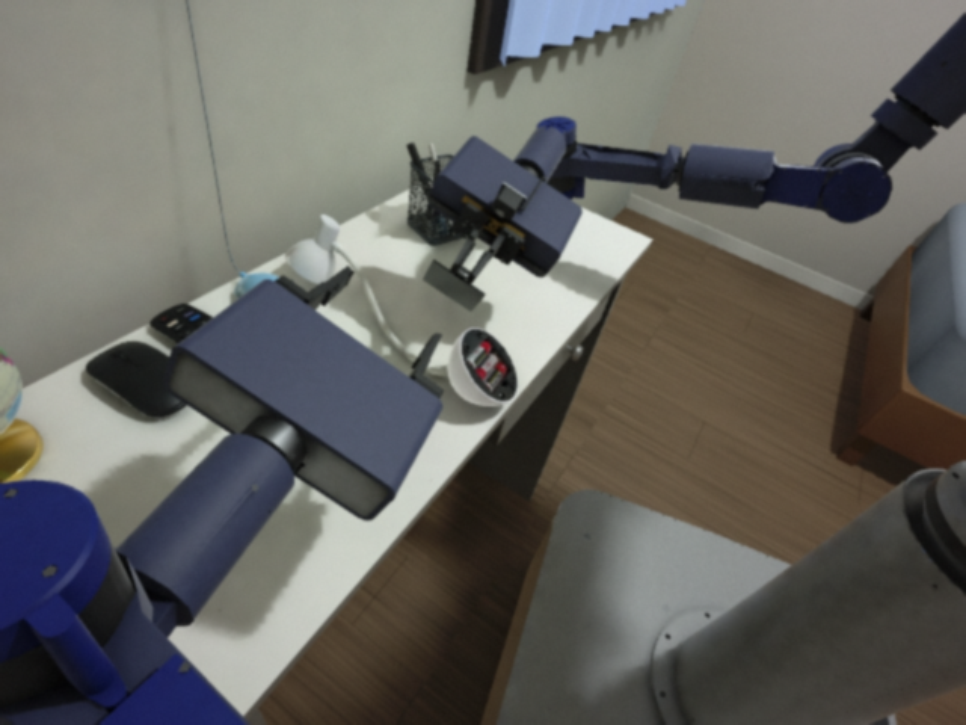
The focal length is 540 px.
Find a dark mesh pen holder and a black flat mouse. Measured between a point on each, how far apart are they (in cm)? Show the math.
Dark mesh pen holder: at (417, 224), depth ≈ 81.3 cm
Black flat mouse: at (142, 387), depth ≈ 50.4 cm
Offset in the image plane ≈ 32.0 cm
Depth offset = 81.3 - 50.4 = 30.9 cm
Total distance = √(offset in the image plane² + depth offset²) = √(32.0² + 30.9²) = 44.5 cm
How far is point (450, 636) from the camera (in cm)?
111.9
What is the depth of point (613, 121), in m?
1.81
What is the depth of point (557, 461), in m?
1.48
